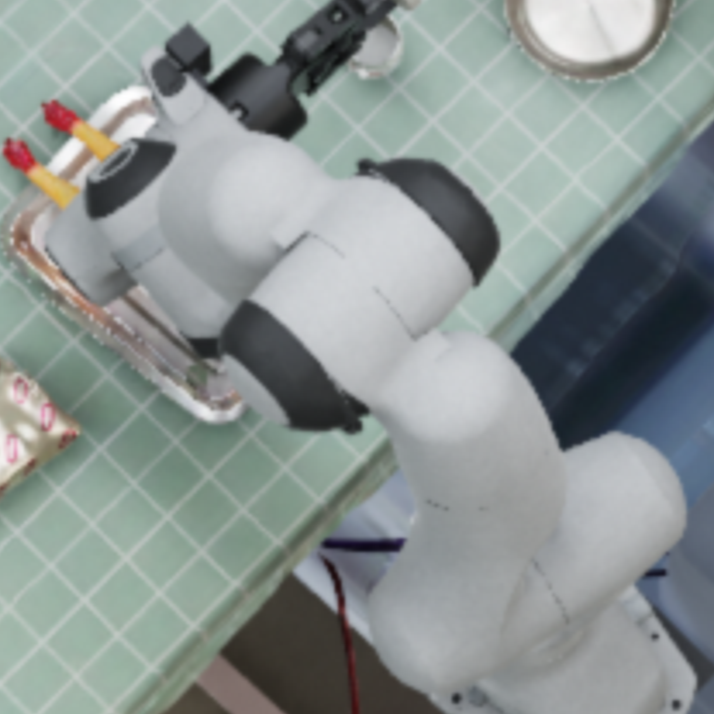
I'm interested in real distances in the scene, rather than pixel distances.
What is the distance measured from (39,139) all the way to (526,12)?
410 mm

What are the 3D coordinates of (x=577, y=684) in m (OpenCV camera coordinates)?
(0.172, 0.255, 4.417)

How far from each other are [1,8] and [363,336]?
0.81 m

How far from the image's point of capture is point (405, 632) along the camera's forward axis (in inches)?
163.09

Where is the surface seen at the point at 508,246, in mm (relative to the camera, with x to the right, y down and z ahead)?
(123, -89, 4584)

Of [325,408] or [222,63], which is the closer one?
[325,408]

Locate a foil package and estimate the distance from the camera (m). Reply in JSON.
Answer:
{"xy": [22, 419], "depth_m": 4.523}

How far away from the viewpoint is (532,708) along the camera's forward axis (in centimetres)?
442.8

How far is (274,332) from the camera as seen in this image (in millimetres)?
3909

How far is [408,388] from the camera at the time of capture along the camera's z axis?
12.935 ft

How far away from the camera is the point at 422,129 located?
4.60 meters

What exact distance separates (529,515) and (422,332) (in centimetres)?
17.4

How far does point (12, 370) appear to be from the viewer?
178.45 inches

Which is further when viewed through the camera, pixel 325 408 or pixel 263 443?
pixel 263 443

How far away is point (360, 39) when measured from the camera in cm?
446.1

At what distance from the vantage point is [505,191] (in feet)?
15.06

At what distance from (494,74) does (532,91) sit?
0.112 ft
